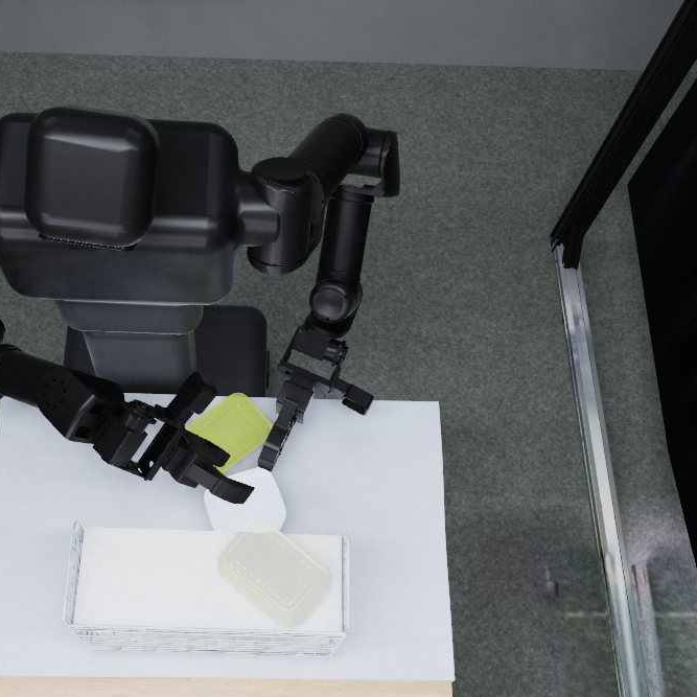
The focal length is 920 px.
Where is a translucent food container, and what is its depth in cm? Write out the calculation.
Location: (261, 574)
Opposite edges: (230, 537), (315, 608)
Size in the image = √((315 - 230)² + (608 - 537)²) = 111 px
Physical size ≈ 16.2 cm
Depth = focal length × physical size / size in the image = 920 × 16.2 / 111 = 134.3 cm
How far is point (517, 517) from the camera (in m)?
2.308
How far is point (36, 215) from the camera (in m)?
1.070
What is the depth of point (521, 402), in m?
2.437
